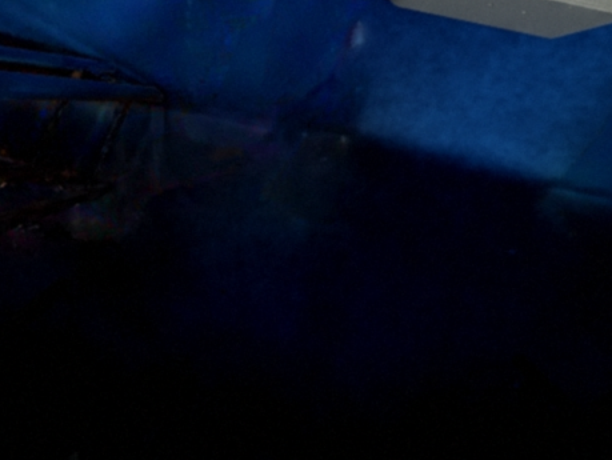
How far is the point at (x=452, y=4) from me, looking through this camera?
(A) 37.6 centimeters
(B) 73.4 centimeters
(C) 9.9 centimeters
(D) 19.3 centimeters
B
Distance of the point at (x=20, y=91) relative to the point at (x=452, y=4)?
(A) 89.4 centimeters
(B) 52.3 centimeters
A
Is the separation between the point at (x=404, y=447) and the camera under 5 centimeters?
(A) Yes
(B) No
B
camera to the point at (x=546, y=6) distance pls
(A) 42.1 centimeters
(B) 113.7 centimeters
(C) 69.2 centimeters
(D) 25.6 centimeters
C
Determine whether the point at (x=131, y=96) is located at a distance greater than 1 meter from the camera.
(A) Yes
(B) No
B
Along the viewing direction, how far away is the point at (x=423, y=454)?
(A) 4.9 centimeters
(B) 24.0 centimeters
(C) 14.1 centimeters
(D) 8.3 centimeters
D
